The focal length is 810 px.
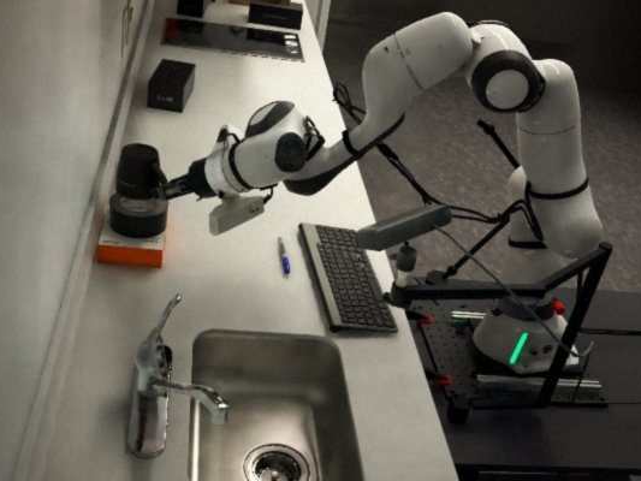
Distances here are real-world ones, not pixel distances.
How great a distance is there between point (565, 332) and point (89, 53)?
3.260 ft

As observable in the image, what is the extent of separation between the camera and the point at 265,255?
5.598 feet

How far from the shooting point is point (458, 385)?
5.353 feet

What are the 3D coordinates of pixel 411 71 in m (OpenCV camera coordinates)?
(0.151, -0.280, 1.336)

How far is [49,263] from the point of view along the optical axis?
115.1cm

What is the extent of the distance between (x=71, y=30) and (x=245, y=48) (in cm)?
167.4

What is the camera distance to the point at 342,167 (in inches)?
57.53

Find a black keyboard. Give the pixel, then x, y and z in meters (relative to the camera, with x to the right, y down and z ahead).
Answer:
(339,261), at (0.040, 0.044, 1.698)

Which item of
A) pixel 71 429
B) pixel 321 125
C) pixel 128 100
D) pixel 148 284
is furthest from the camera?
pixel 321 125

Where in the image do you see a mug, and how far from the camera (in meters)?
(144,173), 1.554 meters

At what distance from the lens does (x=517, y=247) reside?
62.56 inches

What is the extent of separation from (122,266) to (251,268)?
259 mm

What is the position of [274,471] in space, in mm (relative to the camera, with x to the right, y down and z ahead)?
(-81, 408, 1422)

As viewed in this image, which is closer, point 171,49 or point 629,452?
point 629,452

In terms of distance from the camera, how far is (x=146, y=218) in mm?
1583

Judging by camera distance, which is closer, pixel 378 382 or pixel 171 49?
pixel 378 382

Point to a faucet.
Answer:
[149, 367]

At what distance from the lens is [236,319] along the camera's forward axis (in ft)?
4.935

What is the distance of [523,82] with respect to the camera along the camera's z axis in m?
1.293

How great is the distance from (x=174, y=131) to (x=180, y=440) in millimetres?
1114
